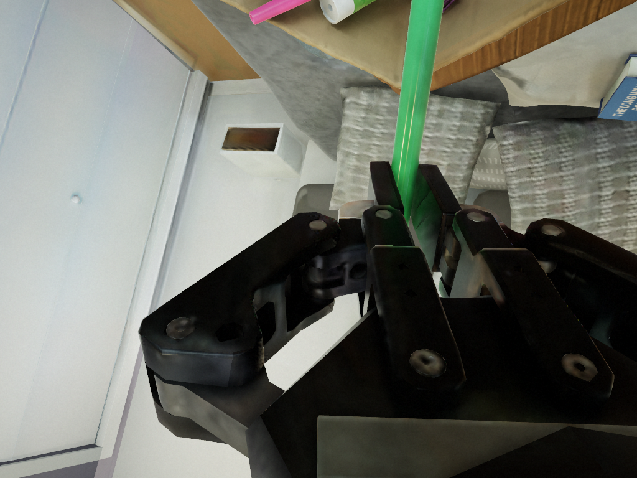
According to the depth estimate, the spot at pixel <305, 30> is 28.2 centimetres from the camera.
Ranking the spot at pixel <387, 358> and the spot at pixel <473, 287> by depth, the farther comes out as the spot at pixel <473, 287>.
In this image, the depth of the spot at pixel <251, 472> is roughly 8.3 centimetres.
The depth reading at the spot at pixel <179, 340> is 8.6 centimetres.
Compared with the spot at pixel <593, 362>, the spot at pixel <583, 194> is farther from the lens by 119.6 centimetres.
